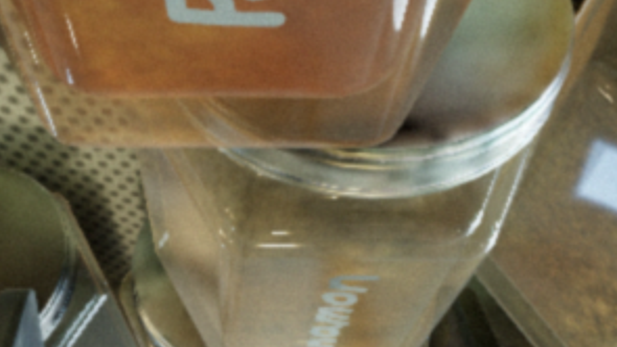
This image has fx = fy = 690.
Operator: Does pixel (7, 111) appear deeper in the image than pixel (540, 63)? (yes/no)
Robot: yes
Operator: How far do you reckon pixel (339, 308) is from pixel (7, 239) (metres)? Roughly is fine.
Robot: roughly 0.11 m
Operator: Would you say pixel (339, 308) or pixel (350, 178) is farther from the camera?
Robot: pixel (339, 308)
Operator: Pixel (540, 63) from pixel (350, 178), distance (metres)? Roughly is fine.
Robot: roughly 0.03 m
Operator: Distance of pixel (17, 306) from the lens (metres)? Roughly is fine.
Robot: roughly 0.12 m
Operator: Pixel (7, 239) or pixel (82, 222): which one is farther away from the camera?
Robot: pixel (82, 222)
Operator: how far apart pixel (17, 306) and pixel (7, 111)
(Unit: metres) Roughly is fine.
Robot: roughly 0.08 m
